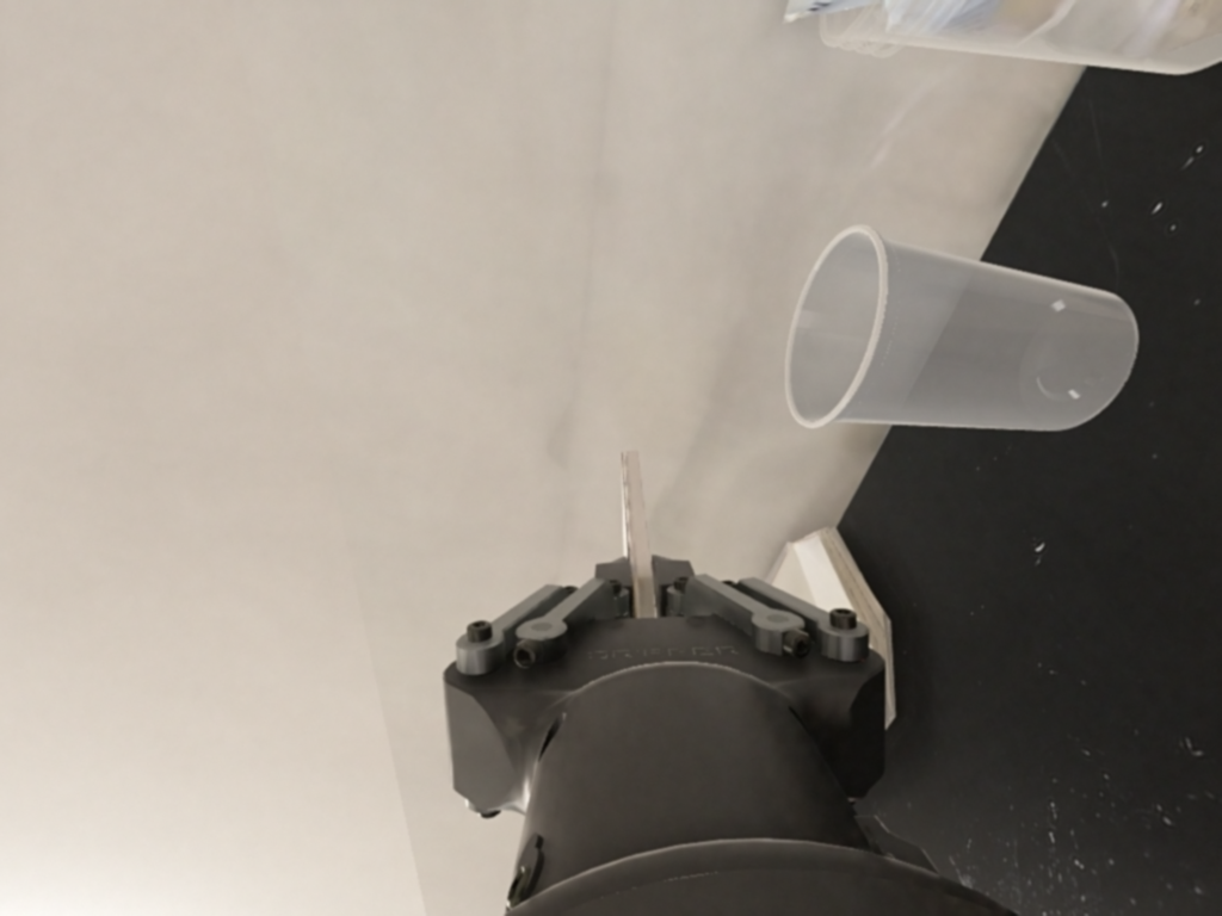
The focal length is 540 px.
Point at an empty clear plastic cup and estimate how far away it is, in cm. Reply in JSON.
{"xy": [895, 366], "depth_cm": 19.9}
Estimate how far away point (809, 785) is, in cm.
6.4
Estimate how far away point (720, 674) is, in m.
0.09
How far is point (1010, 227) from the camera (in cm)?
28.6
